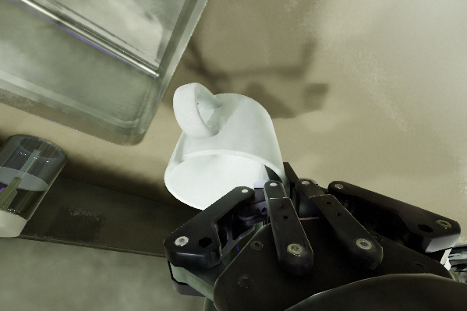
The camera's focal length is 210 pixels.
end effector lateral offset to the soap dispenser near (33, 166) (cm; count left as positive): 28.0
